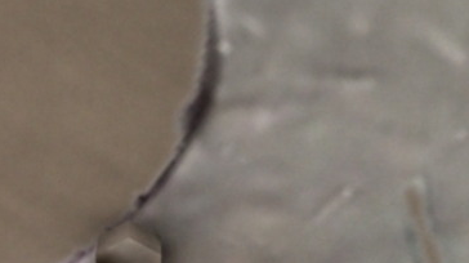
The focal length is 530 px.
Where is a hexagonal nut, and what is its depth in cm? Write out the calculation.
Location: (134, 259)
Edge pixels: (95, 260), (161, 260)
Apparent span = 161 - 95 = 66 px
Actual span ~ 1.6 cm
Distance from the camera = focal length * actual span / apparent span = 530 * 1.6 / 66 = 12.8 cm
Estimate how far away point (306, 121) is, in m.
0.123
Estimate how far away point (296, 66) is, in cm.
11.8
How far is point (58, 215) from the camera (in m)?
0.131
